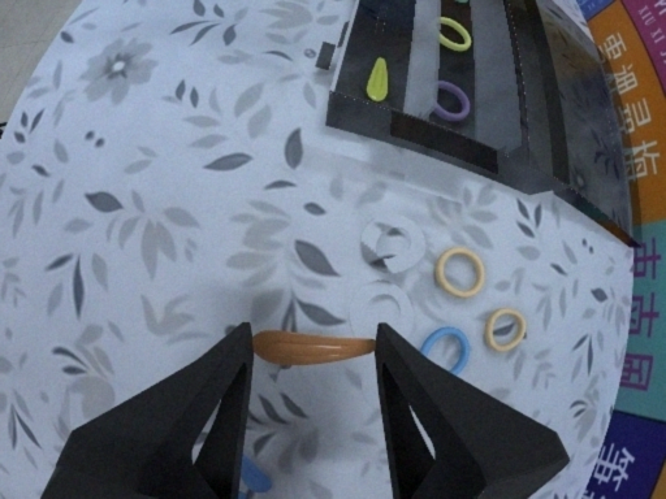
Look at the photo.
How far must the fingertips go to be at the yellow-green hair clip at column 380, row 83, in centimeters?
19.6 centimeters
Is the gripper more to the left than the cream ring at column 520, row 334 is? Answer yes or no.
yes
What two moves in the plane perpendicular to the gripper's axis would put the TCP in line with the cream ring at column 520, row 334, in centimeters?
16.0 centimeters right; 8.1 centimeters down
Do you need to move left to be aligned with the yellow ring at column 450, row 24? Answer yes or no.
no
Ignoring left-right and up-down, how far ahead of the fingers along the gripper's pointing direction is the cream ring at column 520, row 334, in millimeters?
72 millimeters
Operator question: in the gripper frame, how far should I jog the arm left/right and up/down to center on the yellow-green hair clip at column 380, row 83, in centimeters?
5.0 centimeters right; 9.1 centimeters up
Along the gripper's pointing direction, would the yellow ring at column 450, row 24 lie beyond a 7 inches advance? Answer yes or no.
yes
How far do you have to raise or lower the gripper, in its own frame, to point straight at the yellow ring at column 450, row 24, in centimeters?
16.3 centimeters up
